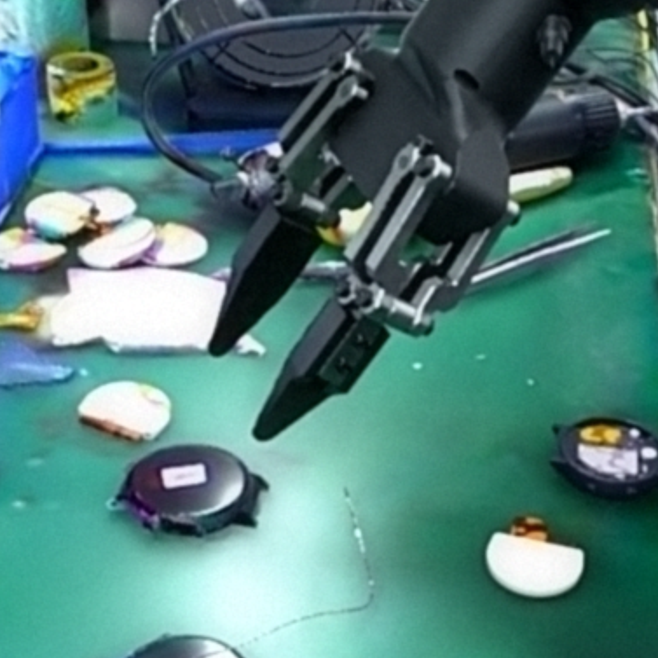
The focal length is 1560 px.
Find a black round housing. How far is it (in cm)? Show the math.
Pixel: (210, 500)
Edge pixels: (122, 483), (258, 495)
Size in the image = √((258 - 122)² + (495 - 483)²) = 137 px
True size ≈ 4.9 cm
Distance = focal length × true size / size in the image = 1560 × 4.9 / 137 = 55.8 cm
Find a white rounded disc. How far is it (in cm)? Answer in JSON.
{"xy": [2, 252], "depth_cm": 69.3}
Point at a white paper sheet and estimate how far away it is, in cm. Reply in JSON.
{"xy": [130, 295], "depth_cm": 67.4}
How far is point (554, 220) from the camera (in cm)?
75.3
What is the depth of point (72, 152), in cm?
77.7
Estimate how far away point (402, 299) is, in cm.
50.2
